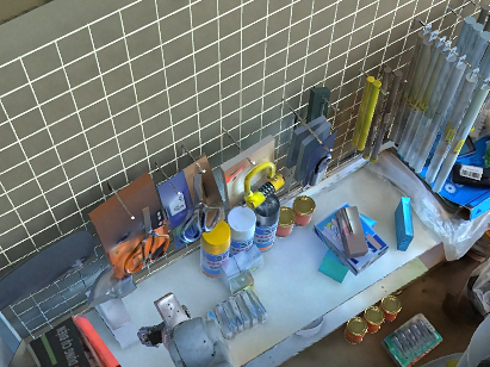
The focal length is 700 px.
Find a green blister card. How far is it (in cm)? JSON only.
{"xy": [405, 343], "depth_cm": 193.0}
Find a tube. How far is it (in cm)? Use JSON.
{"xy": [405, 88], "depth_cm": 155.9}
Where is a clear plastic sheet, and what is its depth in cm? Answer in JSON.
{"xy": [440, 222], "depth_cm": 169.7}
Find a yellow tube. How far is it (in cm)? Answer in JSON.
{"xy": [355, 135], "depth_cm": 160.8}
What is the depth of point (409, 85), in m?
1.544
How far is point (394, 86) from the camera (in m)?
1.499
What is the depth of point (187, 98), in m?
1.217
